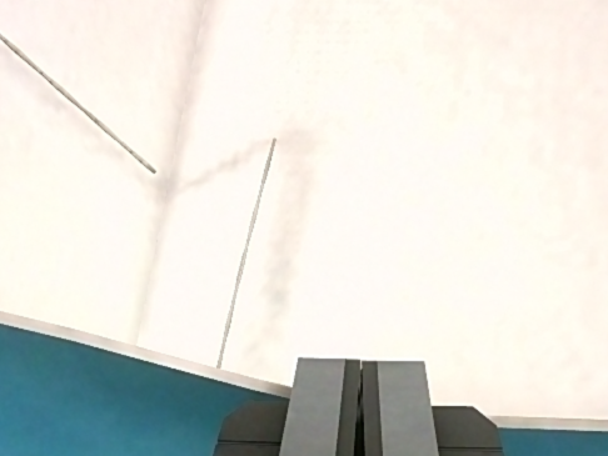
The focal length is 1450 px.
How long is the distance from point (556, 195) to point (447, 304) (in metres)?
0.026

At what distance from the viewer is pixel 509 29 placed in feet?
0.859

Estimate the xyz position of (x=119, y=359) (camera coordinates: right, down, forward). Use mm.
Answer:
(-20, 14, 158)

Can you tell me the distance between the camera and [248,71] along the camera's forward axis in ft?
0.964

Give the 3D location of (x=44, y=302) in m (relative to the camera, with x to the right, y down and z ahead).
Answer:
(-0.044, 0.013, 0.247)

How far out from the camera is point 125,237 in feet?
0.892

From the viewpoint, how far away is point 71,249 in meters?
0.257

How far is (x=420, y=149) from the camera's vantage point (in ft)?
0.853

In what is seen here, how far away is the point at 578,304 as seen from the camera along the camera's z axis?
22.9 cm

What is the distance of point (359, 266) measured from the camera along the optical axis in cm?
25.4

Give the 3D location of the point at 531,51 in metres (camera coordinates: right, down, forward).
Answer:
(0.040, -0.031, 0.257)

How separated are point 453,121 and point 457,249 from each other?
2.6cm

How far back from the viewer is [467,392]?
0.758 ft

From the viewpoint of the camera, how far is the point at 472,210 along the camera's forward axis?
9.77 inches
